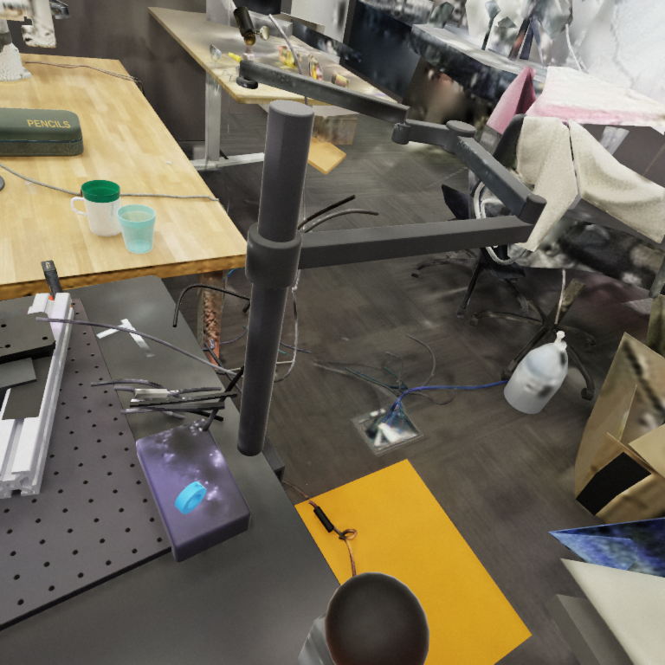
1. What is the range offset of the spot at pixel 34,158 behind the turquoise cup at 138,234?
27.3 centimetres, approximately.
2. farther from camera: the white mug at 100,202 or the dark green case at 52,141?
The dark green case, it's more distant.
3. Compute the depth of the spot at pixel 47,208 in camera coordinates.
The depth is 109.4 centimetres.
4. Next, the distance between the turquoise cup at 138,234 and the spot at pixel 47,208.
About 28.5 centimetres, straight-line.
5. Estimate depth: the spot at pixel 164,508.
The depth is 50.6 centimetres.
